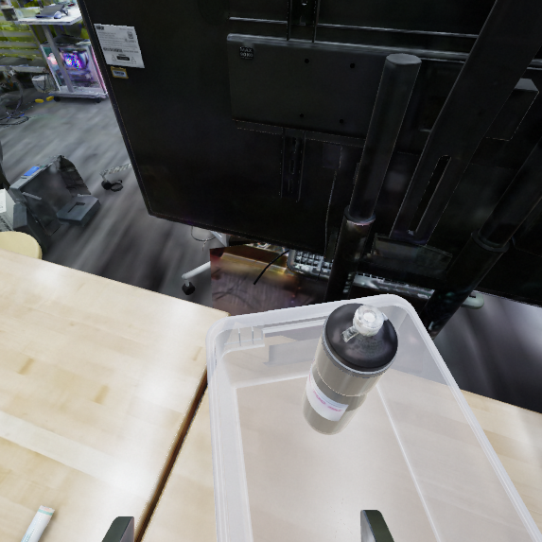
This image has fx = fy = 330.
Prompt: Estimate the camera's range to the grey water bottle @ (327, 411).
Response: Around 40.8 cm

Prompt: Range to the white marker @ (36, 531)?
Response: Around 40.2 cm

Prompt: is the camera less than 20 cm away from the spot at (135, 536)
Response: No

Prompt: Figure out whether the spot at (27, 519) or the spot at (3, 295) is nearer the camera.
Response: The spot at (27, 519)

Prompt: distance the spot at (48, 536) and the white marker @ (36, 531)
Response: Around 1.9 cm

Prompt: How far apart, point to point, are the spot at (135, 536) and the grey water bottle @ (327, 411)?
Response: Around 27.6 cm

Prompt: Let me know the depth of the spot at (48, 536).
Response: Around 41.3 cm

